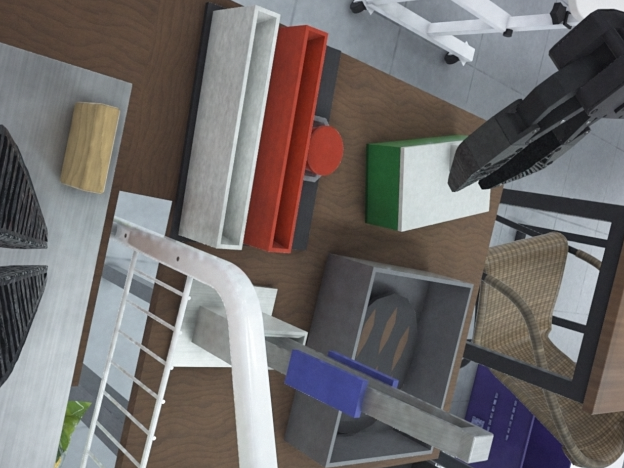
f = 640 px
Between the snack rack located at (254, 357) and the spot at pixel (542, 267), the lens is nearest to the snack rack located at (254, 357).
The holder located at (257, 146) lies at roughly 45.1 centimeters from the camera.
The direct distance between the snack rack located at (254, 357) and the holder located at (257, 146) works out to 16.9 centimeters.
From the viewpoint of this photo, the spot at pixel (235, 118) is 43.7 centimeters away.
From the viewpoint of this photo, the spot at pixel (456, 0) is 150.7 centimeters away.
Looking at the spot at pixel (405, 48) and the spot at pixel (16, 178), the one further back is the spot at pixel (405, 48).
From where the picture was taken, the spot at pixel (182, 447) is about 52.4 centimeters away.
From the lens, the spot at pixel (15, 341) is about 16.5 centimeters away.
